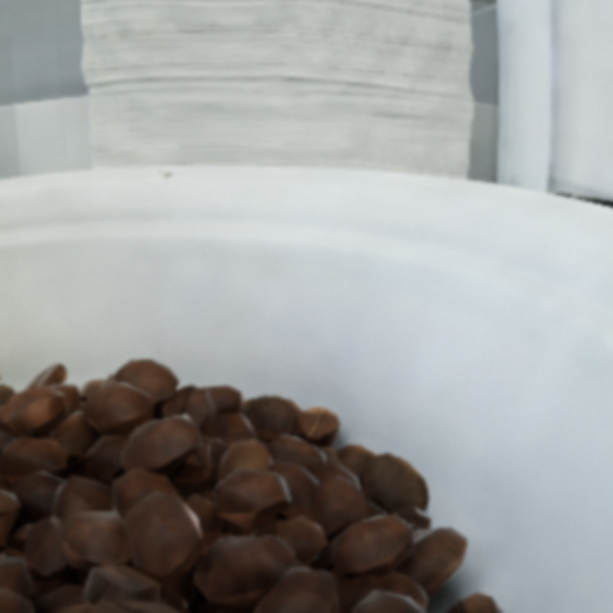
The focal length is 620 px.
If I'm looking through this camera, how far away is the spot at pixel column 121, row 331?
117mm
The spot at pixel column 294, row 77 and the spot at pixel column 499, row 451: which is further from the camera?
The spot at pixel column 294, row 77
From the camera's point of view, is the spot at pixel column 464, row 512 or the spot at pixel column 244, row 150 farther away?
The spot at pixel column 244, row 150
Let me check the distance from the spot at pixel column 121, row 331 to the spot at pixel column 562, row 294.
81mm
Depth estimate for the spot at pixel column 562, row 294, please.
76mm
I'd like the distance from the camera to the spot at pixel column 100, row 414.
77mm
